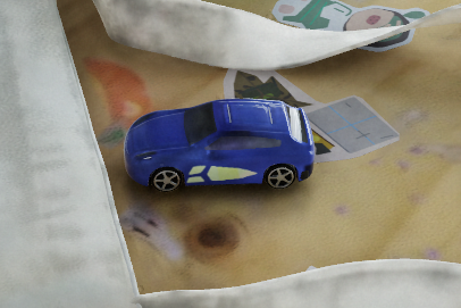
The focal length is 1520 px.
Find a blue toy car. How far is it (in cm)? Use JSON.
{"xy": [189, 146], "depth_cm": 54.2}
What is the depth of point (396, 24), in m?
0.641
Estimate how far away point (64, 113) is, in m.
0.572
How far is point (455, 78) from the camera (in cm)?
61.0
